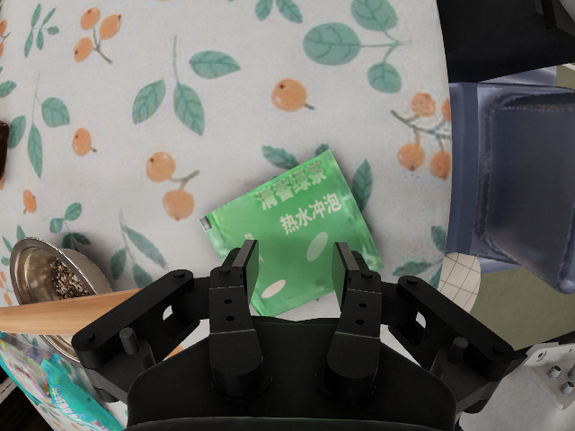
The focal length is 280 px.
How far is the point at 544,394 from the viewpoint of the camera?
0.160 meters

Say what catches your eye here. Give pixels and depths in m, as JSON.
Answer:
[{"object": "steel bowl", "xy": [31, 283], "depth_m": 0.185}]

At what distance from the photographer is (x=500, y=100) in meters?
0.266

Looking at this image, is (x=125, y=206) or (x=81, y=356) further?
(x=125, y=206)

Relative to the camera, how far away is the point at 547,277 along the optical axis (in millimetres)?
201

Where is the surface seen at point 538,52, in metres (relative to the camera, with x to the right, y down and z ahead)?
(0.307, -0.199, 0.204)

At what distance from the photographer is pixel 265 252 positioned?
18.1 cm

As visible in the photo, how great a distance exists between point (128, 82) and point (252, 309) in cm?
19.4

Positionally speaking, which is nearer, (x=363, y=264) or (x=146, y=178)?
(x=363, y=264)

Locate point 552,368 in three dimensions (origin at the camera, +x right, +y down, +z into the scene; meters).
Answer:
(0.303, 0.175, 0.184)

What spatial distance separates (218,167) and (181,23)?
0.106 metres

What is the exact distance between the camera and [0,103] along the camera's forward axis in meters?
0.166

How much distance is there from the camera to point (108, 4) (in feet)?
0.476

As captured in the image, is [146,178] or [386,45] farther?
[146,178]

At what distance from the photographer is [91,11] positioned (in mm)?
146

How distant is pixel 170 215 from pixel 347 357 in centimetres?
16.7

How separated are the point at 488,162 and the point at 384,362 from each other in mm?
356

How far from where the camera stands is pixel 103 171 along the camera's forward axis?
0.182 m
